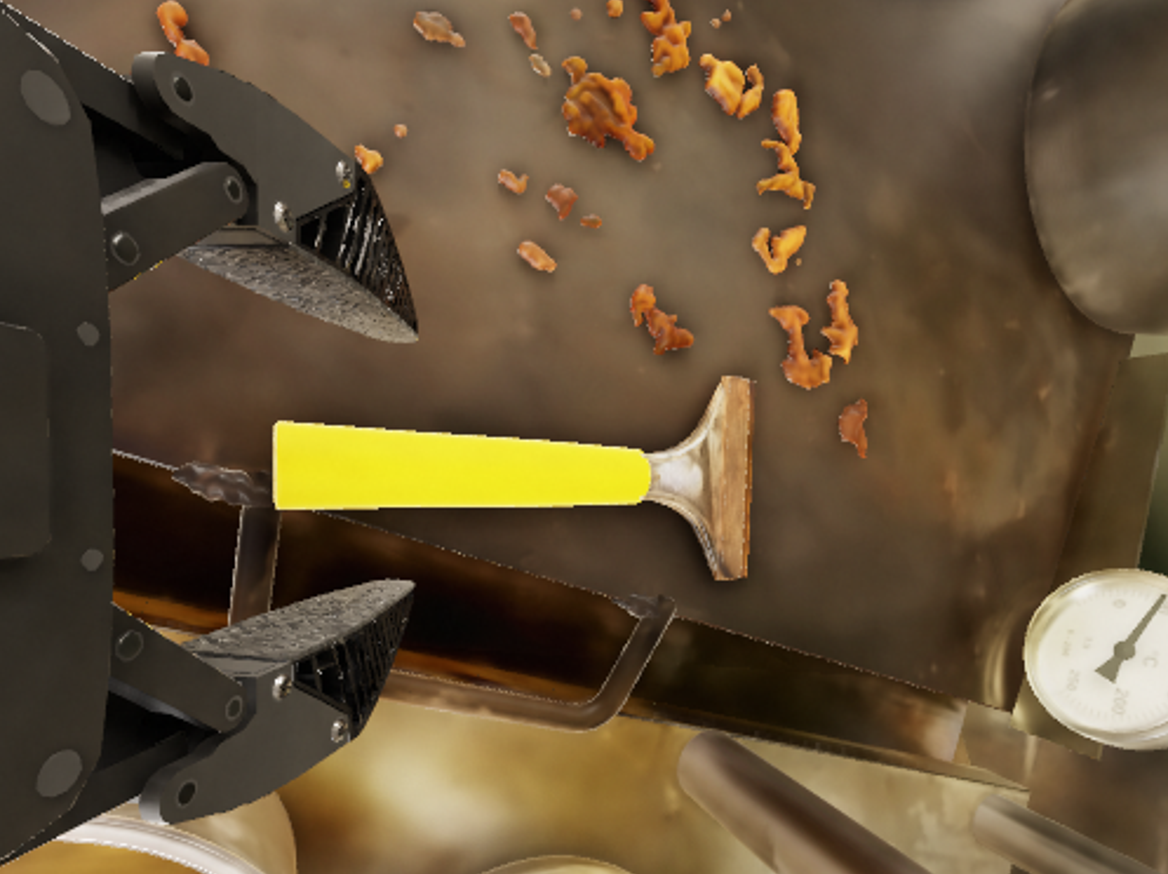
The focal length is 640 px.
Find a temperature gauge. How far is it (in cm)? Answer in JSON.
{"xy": [1162, 640], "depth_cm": 31.6}
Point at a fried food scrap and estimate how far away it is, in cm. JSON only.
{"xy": [598, 102], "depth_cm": 26.9}
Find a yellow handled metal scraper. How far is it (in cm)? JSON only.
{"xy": [320, 459], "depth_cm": 20.4}
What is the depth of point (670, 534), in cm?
30.6
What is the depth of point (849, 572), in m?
0.358
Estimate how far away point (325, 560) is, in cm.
30.0
